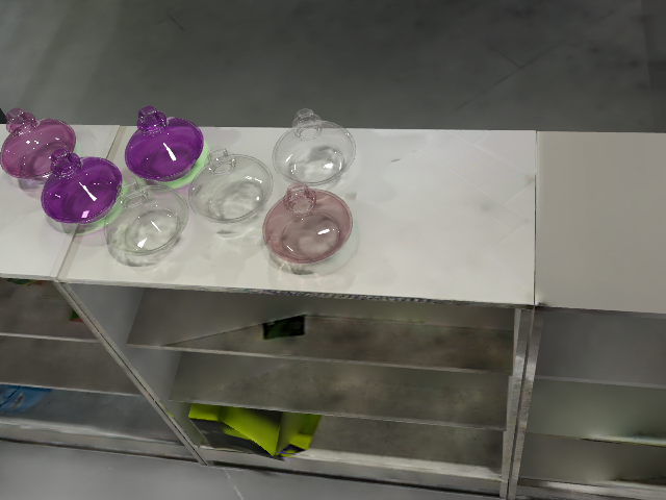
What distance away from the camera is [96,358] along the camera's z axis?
5.974ft

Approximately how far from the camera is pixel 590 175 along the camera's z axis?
1254 millimetres

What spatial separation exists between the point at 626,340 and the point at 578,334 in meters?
0.084

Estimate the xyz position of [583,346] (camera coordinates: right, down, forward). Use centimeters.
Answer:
(45.3, 17.4, 137.5)

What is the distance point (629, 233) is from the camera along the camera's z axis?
117.9 centimetres

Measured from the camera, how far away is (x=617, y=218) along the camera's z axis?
3.933 feet

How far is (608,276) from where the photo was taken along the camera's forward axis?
1.142 meters

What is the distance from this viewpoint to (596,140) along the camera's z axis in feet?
4.248

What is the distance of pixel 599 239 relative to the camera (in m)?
1.182

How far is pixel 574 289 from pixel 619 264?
82mm

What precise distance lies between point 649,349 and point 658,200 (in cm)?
29.9

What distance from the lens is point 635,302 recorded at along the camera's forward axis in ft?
3.646

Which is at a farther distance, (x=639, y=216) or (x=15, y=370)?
(x=15, y=370)

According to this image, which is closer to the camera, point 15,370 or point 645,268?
point 645,268

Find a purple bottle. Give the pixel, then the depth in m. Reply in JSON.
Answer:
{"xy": [77, 202], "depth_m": 1.297}

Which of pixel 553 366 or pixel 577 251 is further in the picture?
pixel 553 366

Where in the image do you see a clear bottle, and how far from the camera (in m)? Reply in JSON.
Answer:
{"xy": [223, 173], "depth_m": 1.226}

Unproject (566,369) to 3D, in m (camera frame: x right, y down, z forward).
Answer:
(0.417, 0.212, 1.355)

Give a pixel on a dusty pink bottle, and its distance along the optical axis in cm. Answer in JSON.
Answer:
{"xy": [316, 216], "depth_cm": 118.4}

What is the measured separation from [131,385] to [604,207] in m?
1.122
